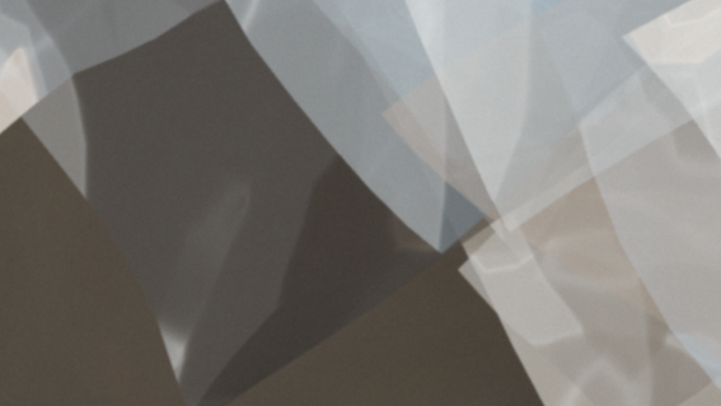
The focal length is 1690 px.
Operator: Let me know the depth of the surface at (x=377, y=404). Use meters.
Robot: 0.259
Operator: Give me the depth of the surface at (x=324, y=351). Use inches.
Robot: 10.2
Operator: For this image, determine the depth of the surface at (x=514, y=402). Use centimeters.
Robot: 25.7
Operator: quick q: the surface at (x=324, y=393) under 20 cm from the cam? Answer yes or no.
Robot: no
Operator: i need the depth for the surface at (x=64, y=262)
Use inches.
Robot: 10.2
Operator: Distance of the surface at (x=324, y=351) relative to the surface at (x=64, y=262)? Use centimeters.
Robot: 4.2
